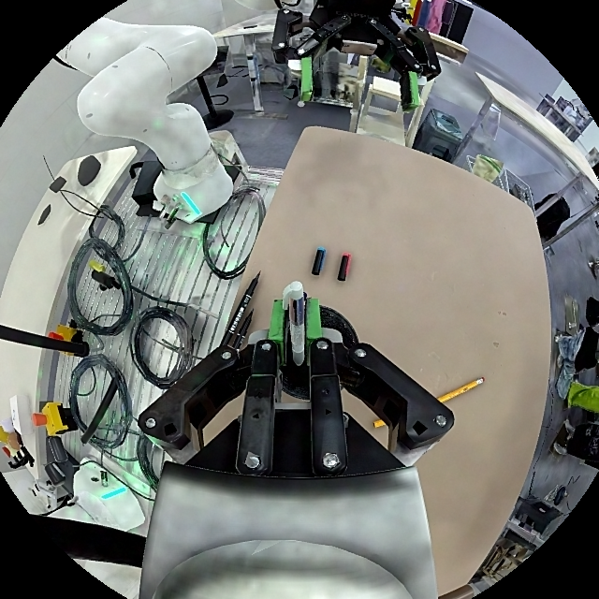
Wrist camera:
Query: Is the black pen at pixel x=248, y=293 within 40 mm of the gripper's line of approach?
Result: No.
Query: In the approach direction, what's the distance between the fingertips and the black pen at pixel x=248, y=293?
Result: 129 mm.
